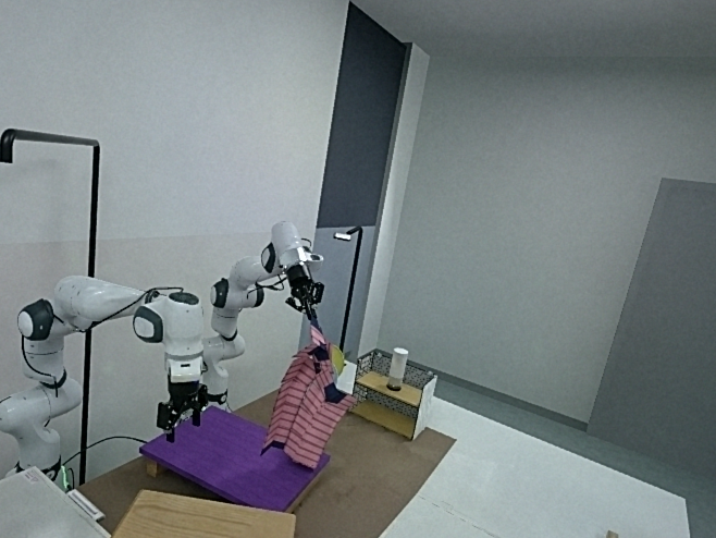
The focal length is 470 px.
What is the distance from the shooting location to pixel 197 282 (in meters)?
2.431

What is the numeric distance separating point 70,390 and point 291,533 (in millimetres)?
912

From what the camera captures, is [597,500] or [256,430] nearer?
[256,430]

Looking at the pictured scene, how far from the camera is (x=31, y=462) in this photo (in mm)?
1325

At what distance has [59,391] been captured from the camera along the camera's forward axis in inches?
52.91

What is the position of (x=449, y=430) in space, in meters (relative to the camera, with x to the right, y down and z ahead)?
(0.395, 0.729, 2.122)

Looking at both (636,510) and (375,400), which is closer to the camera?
(636,510)

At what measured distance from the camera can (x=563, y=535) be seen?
5.197ft

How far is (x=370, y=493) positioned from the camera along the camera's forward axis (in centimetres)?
158.4

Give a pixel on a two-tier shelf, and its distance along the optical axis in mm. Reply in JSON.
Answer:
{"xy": [410, 403], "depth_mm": 1964}

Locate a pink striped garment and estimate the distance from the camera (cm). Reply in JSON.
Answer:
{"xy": [307, 450], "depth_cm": 143.9}

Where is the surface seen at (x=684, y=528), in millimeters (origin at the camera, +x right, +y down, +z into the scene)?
(1143, 926, 1755)

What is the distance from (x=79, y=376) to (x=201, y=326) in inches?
49.95

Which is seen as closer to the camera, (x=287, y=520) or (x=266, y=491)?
(x=287, y=520)

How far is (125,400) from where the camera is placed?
2.178m

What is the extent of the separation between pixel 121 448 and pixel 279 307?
51.20 inches

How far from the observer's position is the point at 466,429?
216.1 cm

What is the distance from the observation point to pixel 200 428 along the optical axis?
159.1 cm

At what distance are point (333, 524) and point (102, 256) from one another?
1.400 m
